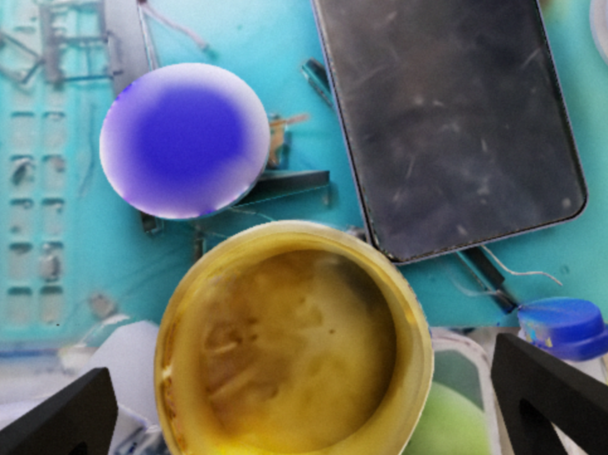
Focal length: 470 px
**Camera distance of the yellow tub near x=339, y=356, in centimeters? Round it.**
15

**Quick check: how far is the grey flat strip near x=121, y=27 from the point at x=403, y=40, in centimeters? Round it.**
9

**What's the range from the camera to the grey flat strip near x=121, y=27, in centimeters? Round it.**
16

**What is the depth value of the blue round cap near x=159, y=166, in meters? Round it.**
0.14

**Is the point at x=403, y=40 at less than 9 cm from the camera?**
No

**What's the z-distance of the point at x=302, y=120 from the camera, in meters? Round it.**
0.16

